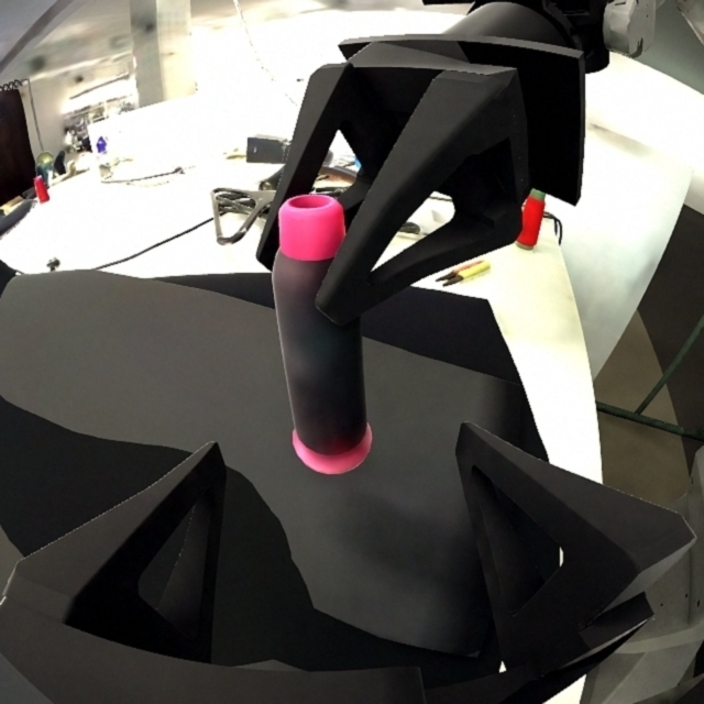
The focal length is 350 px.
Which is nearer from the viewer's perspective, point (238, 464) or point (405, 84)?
point (405, 84)

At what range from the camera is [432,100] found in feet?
0.24

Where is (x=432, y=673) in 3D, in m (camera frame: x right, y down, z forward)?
(0.048, 0.192, 0.143)

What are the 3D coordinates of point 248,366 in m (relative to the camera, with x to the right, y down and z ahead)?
(-0.089, 0.013, 0.292)

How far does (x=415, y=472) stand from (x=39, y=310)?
0.47 m

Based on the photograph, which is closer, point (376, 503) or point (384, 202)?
point (384, 202)

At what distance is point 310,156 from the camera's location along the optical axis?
10.3cm

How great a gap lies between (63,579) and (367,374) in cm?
27.3

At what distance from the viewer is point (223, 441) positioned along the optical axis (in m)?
0.24

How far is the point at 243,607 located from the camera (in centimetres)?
15.7

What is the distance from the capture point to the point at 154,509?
0.06 m

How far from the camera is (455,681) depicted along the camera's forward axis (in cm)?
13.9

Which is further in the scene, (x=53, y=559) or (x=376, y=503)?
(x=376, y=503)

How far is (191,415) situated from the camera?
9.81 inches

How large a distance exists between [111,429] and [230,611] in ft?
0.55

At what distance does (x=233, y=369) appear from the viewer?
28.9cm

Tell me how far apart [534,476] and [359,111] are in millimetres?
125
